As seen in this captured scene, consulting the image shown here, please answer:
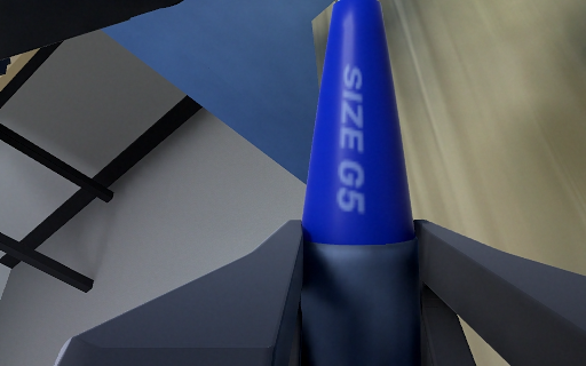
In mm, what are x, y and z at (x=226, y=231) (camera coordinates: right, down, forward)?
(-204, 148, 2005)

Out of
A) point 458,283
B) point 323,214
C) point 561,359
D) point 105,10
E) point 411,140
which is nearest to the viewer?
point 561,359

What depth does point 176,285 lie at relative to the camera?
6.708 ft

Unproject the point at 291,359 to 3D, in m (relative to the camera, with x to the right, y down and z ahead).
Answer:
(0.000, 0.030, 0.113)

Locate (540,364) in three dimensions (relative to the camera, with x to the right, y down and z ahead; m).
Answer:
(0.026, 0.019, 0.069)

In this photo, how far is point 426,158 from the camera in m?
0.376

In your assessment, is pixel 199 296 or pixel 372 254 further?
pixel 372 254

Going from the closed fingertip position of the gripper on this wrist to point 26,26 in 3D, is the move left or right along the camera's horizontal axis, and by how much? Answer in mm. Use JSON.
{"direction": "left", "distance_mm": 183}

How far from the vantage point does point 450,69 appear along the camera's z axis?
40.4cm

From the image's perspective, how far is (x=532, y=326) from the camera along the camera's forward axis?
0.232 ft

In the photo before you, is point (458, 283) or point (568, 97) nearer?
point (458, 283)

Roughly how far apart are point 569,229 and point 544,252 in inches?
0.57

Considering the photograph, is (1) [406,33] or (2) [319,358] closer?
(2) [319,358]

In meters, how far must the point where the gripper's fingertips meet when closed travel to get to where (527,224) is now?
0.194

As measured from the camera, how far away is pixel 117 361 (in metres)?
0.054

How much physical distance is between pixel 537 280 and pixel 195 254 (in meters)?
2.026

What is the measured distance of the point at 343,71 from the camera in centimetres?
11.8

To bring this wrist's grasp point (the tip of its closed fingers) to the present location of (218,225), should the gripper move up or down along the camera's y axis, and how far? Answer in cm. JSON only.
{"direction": "down", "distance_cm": 12.1}

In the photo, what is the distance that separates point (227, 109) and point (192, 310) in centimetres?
59.8

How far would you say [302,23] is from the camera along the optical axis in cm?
59.1

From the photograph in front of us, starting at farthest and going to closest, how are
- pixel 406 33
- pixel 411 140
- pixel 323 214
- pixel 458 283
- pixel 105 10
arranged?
pixel 406 33
pixel 105 10
pixel 411 140
pixel 323 214
pixel 458 283

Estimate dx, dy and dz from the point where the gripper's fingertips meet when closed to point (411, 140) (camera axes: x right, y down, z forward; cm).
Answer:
(5.8, -3.9, 26.1)

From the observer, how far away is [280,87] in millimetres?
640

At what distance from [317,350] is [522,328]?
0.165ft

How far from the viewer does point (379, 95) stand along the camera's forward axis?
0.386 feet

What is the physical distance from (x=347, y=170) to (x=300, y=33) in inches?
19.71

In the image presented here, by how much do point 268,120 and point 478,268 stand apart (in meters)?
0.587
